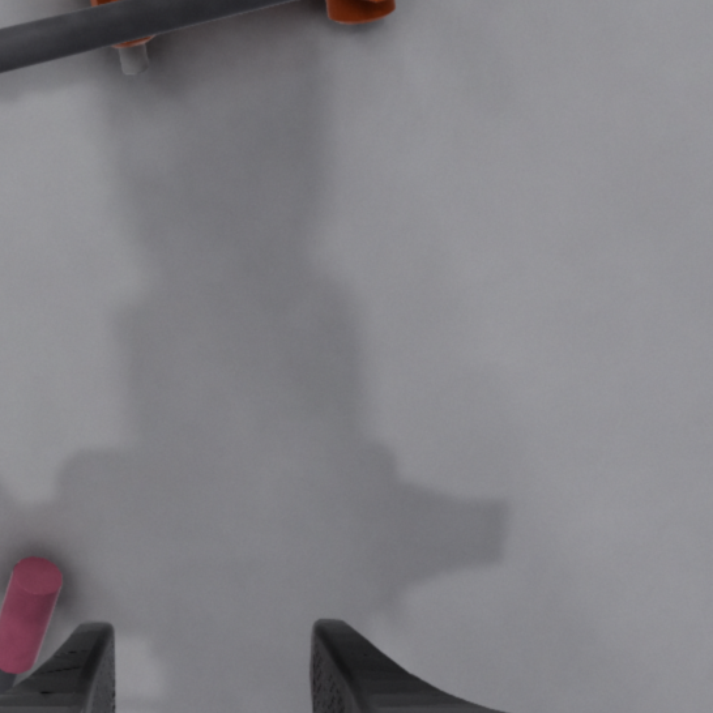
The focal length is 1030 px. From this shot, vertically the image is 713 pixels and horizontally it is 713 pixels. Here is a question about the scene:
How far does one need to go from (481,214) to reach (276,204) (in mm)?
54

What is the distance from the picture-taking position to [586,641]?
1.153ft

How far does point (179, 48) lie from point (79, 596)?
15.5 centimetres

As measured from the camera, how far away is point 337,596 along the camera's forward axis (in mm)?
316

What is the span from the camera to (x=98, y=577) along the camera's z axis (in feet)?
0.951

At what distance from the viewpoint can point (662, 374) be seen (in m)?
0.310

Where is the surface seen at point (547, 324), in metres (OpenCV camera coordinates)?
(0.050, -0.010, 0.291)

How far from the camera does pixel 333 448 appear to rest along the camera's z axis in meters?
0.291

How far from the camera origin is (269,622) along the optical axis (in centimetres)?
31.4

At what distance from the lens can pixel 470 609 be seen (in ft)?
1.090

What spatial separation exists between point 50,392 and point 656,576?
0.194m

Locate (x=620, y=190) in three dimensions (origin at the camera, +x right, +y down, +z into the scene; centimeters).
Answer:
(6.7, -4.4, 27.8)

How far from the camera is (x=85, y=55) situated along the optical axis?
0.722 ft
